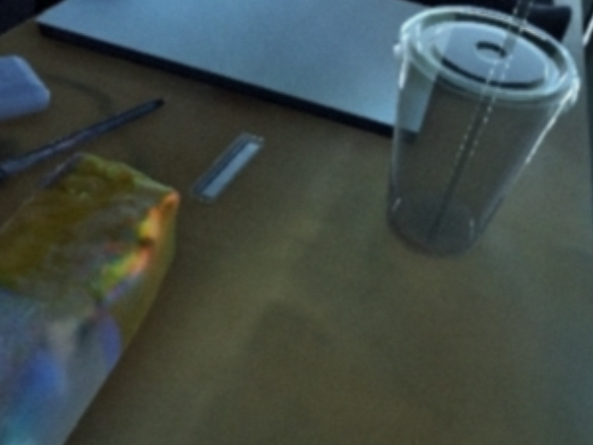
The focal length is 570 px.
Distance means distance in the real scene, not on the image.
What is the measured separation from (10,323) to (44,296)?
0.046 ft

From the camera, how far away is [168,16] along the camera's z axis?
47.7 centimetres

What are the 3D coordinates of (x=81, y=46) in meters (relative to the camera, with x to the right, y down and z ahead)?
(-0.157, -0.136, 0.460)

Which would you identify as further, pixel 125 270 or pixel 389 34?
pixel 389 34

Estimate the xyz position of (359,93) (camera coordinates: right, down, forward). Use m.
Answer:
(0.050, -0.099, 0.428)

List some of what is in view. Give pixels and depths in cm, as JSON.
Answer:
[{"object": "dark pen", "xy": [42, 152], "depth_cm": 36.8}, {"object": "small clear rectangular strip", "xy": [243, 148], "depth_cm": 38.8}, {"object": "small white block", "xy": [8, 91], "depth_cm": 38.4}, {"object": "clear plastic cup", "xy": [446, 197], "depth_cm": 29.4}]

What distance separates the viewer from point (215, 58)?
44.3cm

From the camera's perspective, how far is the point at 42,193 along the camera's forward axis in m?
0.276

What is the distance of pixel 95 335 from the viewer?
0.780ft

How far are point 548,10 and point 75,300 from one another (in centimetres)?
45.7

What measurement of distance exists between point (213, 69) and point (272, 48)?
0.056 meters

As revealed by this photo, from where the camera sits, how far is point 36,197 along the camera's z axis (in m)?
0.275

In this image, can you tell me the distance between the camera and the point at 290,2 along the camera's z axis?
1.678 feet

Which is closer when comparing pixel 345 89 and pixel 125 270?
pixel 125 270

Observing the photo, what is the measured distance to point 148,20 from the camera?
1.544 feet

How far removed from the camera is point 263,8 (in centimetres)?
50.0

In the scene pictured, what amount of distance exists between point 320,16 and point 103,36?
0.176 m
